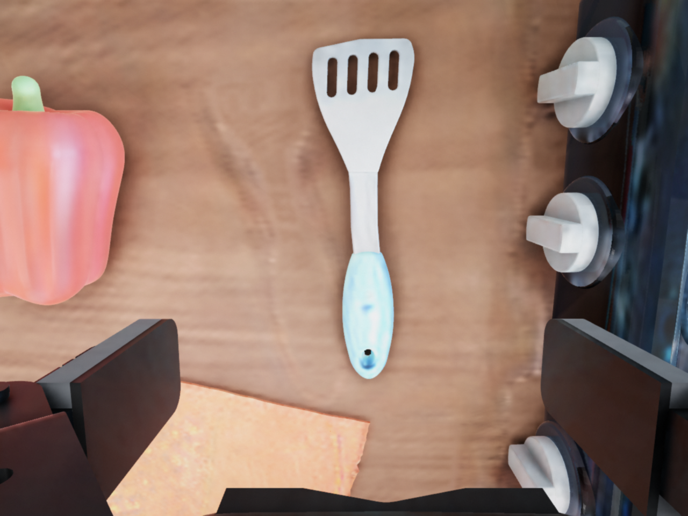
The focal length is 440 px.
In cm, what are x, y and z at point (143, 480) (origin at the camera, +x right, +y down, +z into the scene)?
(-8.4, 9.3, 18.4)

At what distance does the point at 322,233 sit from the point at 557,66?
0.349ft

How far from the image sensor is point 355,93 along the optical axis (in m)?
0.161

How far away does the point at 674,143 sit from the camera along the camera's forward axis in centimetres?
12.5

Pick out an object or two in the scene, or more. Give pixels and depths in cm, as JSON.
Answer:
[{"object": "stove knob", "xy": [573, 91], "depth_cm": 13.5}, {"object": "toy slotted spatula", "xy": [363, 294], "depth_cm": 16.1}]

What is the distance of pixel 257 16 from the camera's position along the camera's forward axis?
0.513ft

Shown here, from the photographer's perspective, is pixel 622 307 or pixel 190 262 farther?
pixel 190 262

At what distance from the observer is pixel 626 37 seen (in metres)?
0.129

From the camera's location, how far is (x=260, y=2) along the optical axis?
15.6 cm

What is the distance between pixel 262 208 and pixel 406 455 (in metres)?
0.120

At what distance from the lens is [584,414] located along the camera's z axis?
0.279 feet

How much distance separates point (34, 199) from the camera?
12.6 centimetres

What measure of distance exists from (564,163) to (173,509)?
0.213 metres

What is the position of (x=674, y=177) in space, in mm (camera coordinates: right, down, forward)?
(95, -23, 126)

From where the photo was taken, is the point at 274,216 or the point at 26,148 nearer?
the point at 26,148

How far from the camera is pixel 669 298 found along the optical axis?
13.3 cm

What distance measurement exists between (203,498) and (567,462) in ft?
0.479

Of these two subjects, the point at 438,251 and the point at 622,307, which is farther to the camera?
the point at 438,251
